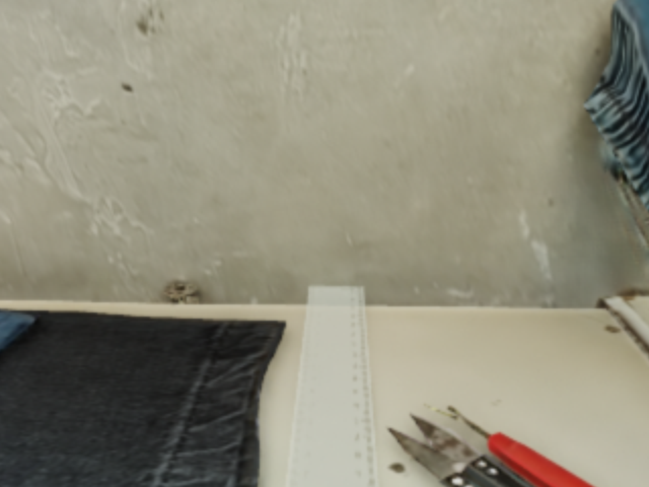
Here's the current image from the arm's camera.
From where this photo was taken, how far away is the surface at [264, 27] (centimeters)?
Roughly 28 cm from the viewpoint.
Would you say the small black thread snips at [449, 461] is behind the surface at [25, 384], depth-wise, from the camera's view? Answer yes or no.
no
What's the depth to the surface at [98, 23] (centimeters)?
Close to 28 cm.
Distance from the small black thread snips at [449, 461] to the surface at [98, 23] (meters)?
0.26 m or so.
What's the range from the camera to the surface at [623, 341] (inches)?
Maybe 10 in.
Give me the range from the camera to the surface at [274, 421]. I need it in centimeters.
Approximately 20 cm.
